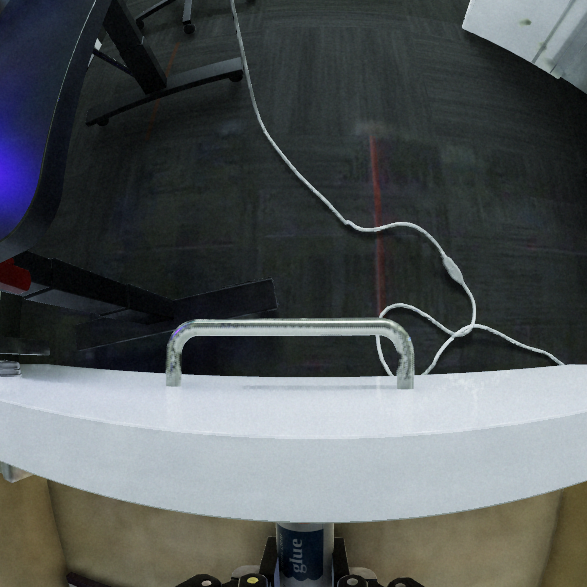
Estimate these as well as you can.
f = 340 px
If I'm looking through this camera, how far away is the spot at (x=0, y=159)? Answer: Approximately 4.4 inches
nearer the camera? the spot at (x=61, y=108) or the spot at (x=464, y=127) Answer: The spot at (x=61, y=108)
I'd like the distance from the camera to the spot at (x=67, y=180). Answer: Approximately 41.0 inches
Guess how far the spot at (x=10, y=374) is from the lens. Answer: Approximately 4.5 inches
